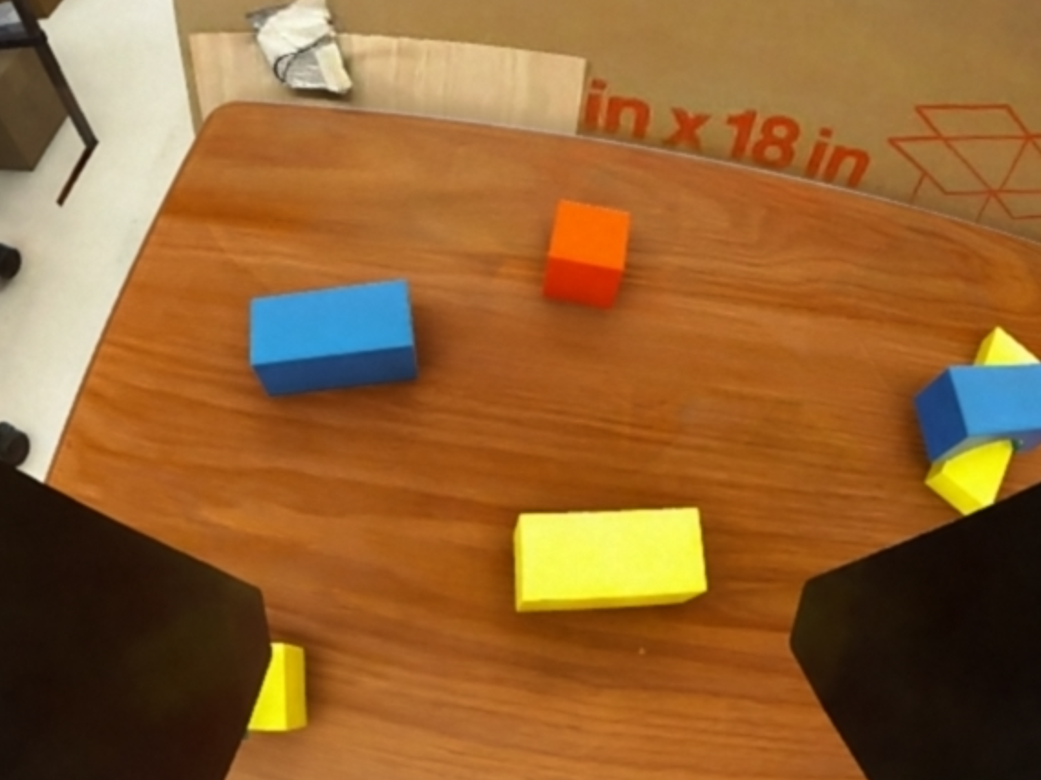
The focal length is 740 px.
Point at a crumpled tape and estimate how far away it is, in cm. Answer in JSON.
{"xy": [311, 55], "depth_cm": 35.3}
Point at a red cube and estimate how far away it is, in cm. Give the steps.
Pixel: (579, 232)
Opposite edges: (578, 302), (596, 206)
Span in the image = sqrt((596 - 578)^2 + (302 - 206)^2) = 98 px
Physical span: about 4.0 cm
Depth = focal length * physical span / span in the image = 740 * 4.0 / 98 = 30.2 cm
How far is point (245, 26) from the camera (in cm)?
35.3
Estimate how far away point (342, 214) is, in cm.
32.3
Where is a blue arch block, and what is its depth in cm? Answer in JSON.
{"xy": [963, 421], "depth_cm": 23.2}
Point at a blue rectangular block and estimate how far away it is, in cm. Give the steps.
Pixel: (346, 326)
Opposite edges: (250, 348), (412, 329)
Span in the image = sqrt((412 - 250)^2 + (348 - 329)^2) = 163 px
Physical span: about 6.0 cm
Depth = focal length * physical span / span in the image = 740 * 6.0 / 163 = 27.2 cm
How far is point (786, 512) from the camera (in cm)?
26.2
